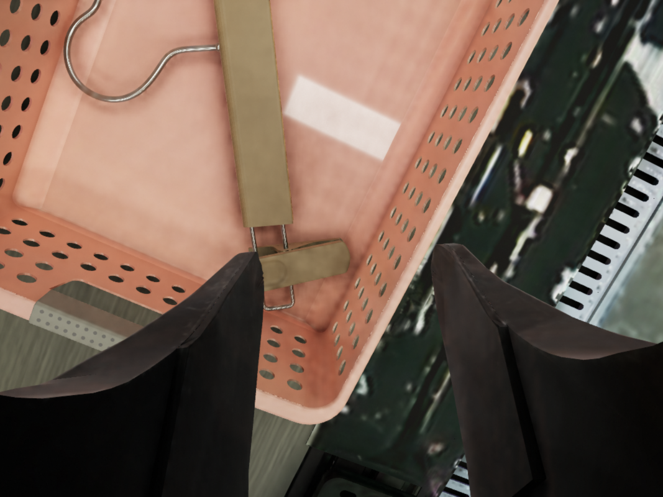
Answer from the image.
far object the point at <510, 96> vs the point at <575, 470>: The point at <510, 96>.
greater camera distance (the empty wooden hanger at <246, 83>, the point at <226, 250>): The point at <226, 250>.
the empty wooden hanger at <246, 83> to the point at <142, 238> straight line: 4.4 in.
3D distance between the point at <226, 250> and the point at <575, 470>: 10.8 in.
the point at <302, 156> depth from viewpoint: 12.0 in.
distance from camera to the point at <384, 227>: 11.6 in.
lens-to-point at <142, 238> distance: 12.5 in.
